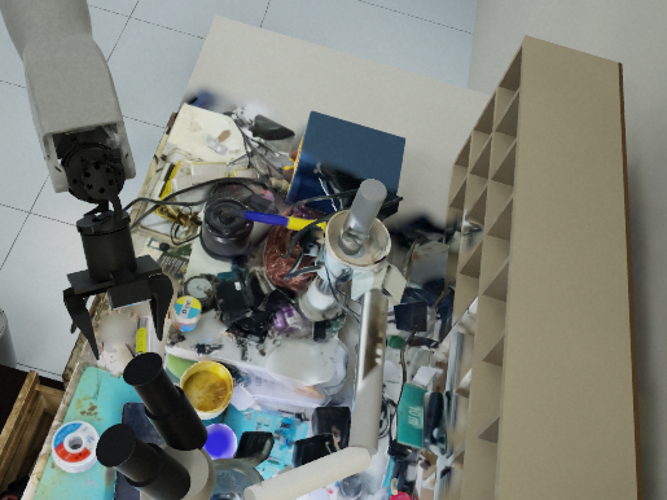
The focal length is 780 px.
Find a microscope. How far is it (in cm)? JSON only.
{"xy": [179, 451], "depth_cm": 69.8}
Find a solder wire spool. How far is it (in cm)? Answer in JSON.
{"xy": [73, 446], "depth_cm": 97.9}
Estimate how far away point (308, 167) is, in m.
1.126
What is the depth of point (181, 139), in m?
1.275
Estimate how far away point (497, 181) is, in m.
1.077
